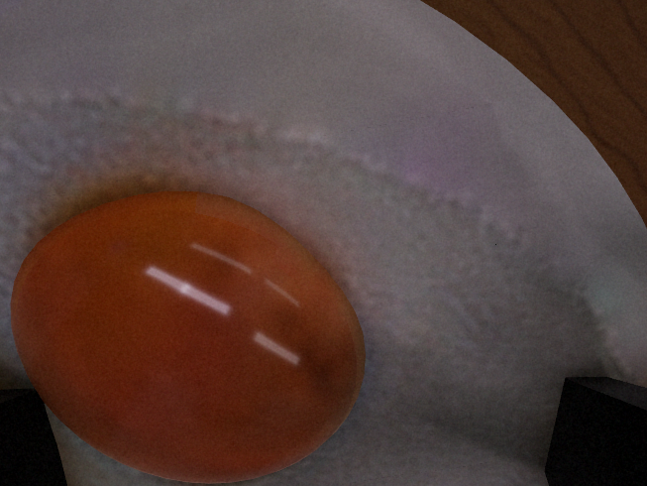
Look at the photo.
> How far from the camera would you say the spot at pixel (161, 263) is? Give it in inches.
Estimated at 2.7 inches.
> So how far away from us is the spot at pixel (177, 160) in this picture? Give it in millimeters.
Estimated at 69 millimeters.
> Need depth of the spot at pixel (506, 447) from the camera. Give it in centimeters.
About 9.0 centimeters.
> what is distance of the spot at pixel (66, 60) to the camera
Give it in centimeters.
6.3 centimeters from the camera.
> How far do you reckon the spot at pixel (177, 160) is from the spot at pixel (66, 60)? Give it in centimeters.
~1.3 centimeters
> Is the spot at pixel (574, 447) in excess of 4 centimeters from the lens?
yes
